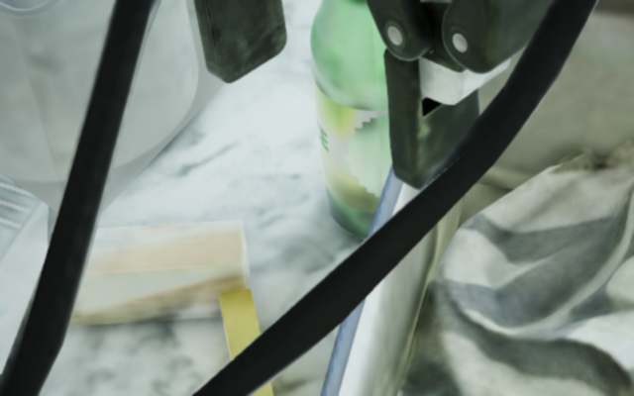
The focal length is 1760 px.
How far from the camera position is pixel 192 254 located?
67.7 cm

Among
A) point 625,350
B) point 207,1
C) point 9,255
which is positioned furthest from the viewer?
point 9,255

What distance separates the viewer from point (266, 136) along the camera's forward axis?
0.76 m

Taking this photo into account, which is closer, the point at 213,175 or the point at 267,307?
the point at 267,307

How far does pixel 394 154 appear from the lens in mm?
384

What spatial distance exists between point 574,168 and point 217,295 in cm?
14.9

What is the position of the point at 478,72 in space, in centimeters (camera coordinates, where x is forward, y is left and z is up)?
(34.3, -3.2, 2.4)

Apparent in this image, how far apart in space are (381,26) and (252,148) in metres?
0.40

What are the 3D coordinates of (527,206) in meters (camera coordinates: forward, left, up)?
(0.688, -0.082, -0.003)

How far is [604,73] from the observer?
26.34 inches

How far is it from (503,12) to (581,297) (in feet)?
1.05

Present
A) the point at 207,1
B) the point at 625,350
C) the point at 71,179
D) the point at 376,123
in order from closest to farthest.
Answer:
the point at 71,179
the point at 207,1
the point at 625,350
the point at 376,123

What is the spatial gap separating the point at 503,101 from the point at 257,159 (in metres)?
0.55

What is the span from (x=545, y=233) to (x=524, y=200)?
1.6 cm

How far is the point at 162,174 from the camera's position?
0.75m

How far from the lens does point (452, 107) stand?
381 millimetres

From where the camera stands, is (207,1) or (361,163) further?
(361,163)

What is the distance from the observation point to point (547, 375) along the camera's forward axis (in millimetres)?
589

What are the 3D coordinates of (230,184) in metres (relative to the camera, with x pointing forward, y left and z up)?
(0.742, 0.037, 0.006)

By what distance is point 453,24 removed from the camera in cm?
34.1

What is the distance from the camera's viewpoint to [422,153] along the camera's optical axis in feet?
1.25

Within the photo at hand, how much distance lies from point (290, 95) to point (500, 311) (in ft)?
0.59
